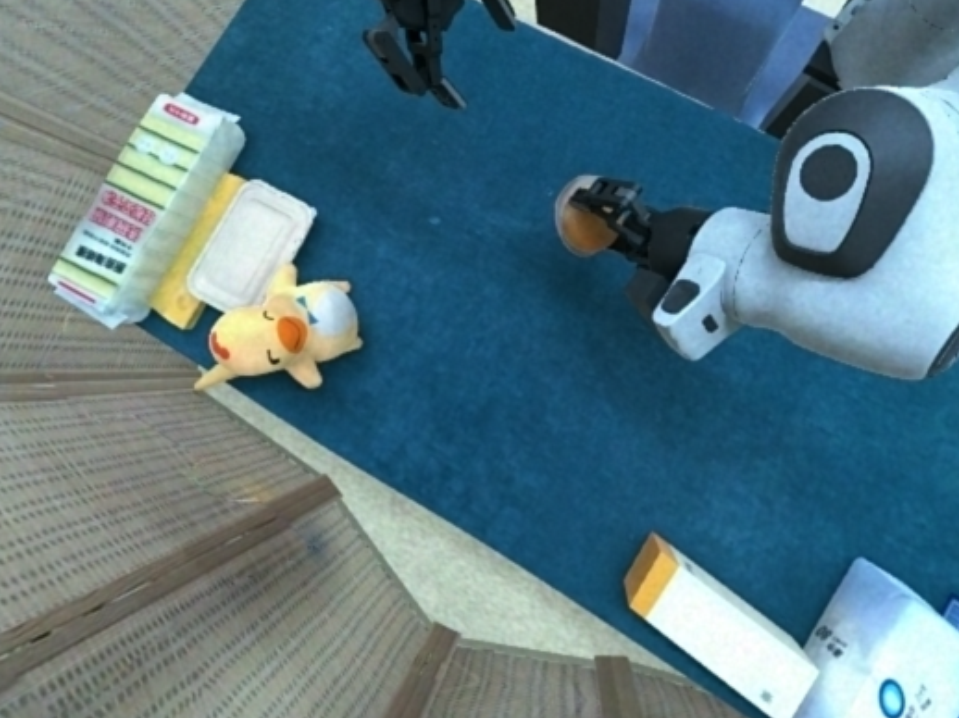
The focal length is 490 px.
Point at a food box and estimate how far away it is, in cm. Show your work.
Location: (232, 282)
Endpoints: (216, 307), (285, 192)
Size in pixels = sqrt((285 - 216)^2 + (307 - 192)^2) = 134 px
Physical size: about 18.9 cm
Depth = focal length * physical size / size in pixels = 490 * 18.9 / 134 = 69.1 cm
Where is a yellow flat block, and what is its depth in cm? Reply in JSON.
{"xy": [173, 282], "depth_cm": 71.8}
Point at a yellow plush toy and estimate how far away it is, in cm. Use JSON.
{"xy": [315, 321], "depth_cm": 61.7}
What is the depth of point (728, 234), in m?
0.373
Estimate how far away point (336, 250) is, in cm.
72.8
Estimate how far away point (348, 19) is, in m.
0.785
